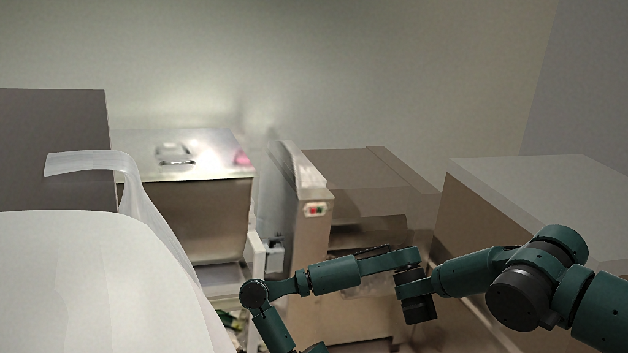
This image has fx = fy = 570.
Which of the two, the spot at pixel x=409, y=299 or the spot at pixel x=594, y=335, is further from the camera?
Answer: The spot at pixel x=409, y=299.
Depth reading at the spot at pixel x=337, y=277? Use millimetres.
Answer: 1046 mm.
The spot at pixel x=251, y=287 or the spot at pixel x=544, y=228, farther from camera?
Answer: The spot at pixel x=251, y=287.
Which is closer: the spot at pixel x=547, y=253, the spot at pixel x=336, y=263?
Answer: The spot at pixel x=547, y=253.
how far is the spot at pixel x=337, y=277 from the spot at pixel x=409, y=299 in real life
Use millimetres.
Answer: 138 mm.
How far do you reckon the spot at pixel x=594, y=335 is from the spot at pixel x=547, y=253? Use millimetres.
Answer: 115 mm.
